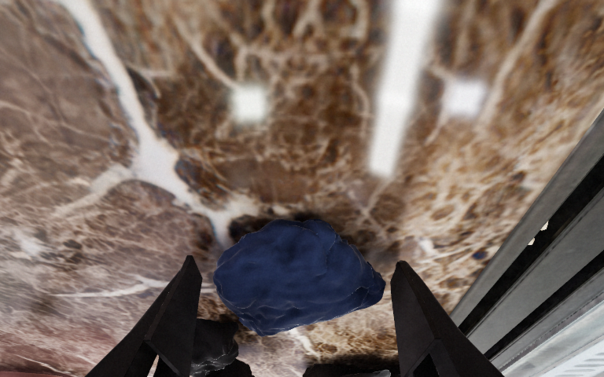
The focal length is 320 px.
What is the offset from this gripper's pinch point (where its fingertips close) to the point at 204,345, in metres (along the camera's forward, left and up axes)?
(0.036, 0.045, -0.046)

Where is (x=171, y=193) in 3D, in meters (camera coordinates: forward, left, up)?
(0.097, 0.039, -0.002)

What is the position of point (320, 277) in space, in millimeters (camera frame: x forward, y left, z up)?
(96, -5, -26)

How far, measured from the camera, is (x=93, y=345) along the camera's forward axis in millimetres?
185

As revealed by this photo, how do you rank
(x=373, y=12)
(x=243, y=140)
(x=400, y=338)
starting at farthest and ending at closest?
(x=400, y=338), (x=243, y=140), (x=373, y=12)

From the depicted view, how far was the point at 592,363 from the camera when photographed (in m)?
0.202

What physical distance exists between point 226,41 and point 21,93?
0.050 m

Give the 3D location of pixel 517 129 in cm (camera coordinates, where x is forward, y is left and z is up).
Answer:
(8.2, -5.5, 1.5)

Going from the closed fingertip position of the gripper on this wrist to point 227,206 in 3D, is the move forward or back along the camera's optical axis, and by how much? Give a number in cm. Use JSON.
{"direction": "back", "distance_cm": 1.7}

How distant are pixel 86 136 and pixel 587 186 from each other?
0.496ft

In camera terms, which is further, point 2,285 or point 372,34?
point 2,285

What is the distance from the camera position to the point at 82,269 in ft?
0.417

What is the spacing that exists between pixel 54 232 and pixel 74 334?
9.7cm

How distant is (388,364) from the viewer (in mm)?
213

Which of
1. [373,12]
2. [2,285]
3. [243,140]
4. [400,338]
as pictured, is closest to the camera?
[373,12]

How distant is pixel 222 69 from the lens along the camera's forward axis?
70 millimetres

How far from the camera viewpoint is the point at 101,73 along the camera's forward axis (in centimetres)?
7.1

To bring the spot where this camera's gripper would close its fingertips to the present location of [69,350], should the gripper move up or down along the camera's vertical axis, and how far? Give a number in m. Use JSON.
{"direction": "down", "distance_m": 0.065}

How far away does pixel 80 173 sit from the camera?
0.091 m

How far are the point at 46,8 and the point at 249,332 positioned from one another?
0.159 meters

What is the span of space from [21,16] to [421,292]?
117 millimetres

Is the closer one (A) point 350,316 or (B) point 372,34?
(B) point 372,34

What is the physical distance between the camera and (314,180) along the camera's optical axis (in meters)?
0.094

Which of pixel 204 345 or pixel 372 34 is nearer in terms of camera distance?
pixel 372 34

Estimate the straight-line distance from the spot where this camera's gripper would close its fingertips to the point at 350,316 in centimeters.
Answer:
5.8

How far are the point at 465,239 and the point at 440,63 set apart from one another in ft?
0.230

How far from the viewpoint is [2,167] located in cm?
9.0
